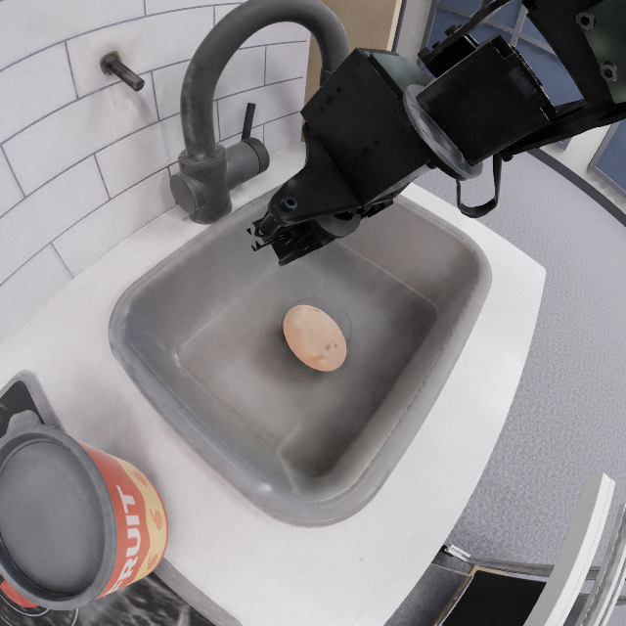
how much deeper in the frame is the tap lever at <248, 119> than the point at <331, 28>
70 mm
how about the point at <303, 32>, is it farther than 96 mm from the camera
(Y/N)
Y
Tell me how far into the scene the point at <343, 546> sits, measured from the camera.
114 mm
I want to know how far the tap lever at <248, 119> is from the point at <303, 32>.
102 mm
